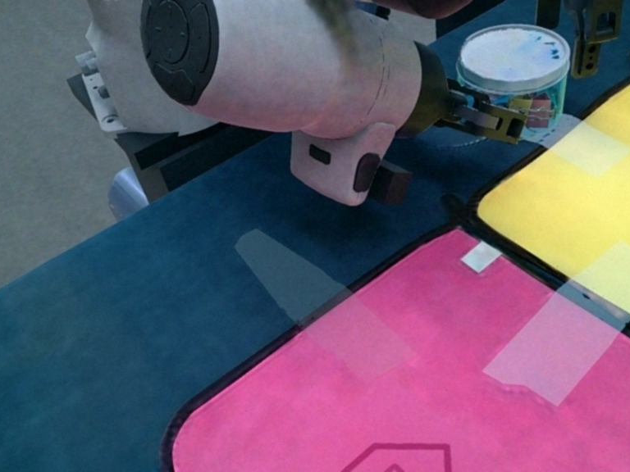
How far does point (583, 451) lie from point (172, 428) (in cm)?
26.4

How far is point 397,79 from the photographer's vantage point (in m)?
0.424

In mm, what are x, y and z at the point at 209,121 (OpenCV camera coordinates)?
(-108, -117, 676)

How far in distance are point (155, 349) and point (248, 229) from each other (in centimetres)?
13.6

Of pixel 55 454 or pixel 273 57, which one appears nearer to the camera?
pixel 273 57

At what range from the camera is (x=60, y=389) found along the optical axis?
1.602ft

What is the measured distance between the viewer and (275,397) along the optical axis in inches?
17.70

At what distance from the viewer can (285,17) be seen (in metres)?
0.347

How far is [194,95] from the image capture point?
0.347m

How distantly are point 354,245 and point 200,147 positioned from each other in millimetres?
229

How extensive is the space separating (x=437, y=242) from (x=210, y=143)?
28.4 centimetres

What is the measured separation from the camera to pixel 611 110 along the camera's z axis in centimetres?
61.4

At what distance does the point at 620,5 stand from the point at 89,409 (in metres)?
0.501

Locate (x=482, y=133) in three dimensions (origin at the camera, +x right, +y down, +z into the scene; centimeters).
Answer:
(12.6, -7.7, 48.4)

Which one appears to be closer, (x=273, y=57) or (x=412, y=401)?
(x=273, y=57)

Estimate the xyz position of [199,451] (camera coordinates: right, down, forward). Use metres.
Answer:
(-0.075, 0.140, 0.430)

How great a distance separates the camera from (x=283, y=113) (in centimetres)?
37.4

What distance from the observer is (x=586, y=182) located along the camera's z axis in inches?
21.62

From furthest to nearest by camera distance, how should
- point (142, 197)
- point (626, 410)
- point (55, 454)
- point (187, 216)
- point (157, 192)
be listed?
point (142, 197) > point (157, 192) > point (187, 216) > point (55, 454) > point (626, 410)

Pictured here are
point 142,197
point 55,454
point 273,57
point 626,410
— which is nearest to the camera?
point 273,57

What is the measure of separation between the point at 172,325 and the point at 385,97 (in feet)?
0.795

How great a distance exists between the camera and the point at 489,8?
0.871 meters
